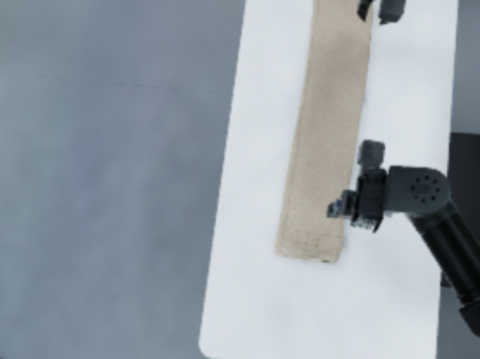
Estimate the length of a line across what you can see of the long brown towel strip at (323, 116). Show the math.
Real span ~ 16.0 cm
Edges: (299, 112), (358, 122)
Span in pixels = sqrt((358 - 299)**2 + (122 - 112)**2) = 60 px
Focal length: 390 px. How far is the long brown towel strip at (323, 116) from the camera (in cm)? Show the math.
Distance from the camera = focal length * real span / span in pixels = 390 * 16.0 / 60 = 104.0 cm
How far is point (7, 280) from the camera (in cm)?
182.2
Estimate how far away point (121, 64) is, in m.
1.945
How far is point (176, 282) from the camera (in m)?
1.799
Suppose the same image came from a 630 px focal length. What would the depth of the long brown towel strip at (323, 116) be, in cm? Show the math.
Distance from the camera = focal length * real span / span in pixels = 630 * 16.0 / 60 = 168.0 cm
